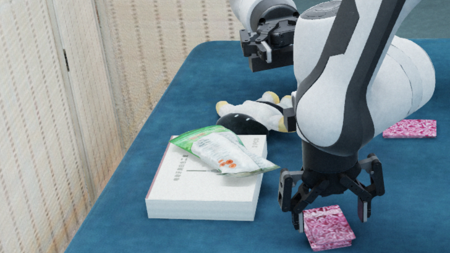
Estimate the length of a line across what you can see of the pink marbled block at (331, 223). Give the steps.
True span: about 5.9 cm
Edges: (308, 228), (347, 221)
Apparent span = sqrt((347 - 308)^2 + (228 - 221)^2) = 40 px
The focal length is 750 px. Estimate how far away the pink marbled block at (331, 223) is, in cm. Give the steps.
Depth = focal length * true span / apparent span = 750 * 5.9 / 40 = 110.6 cm
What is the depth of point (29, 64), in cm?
132.9
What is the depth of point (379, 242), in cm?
109.9
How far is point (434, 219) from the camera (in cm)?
112.3
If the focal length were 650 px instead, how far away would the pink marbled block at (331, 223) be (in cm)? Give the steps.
Depth = focal length * true span / apparent span = 650 * 5.9 / 40 = 95.9 cm
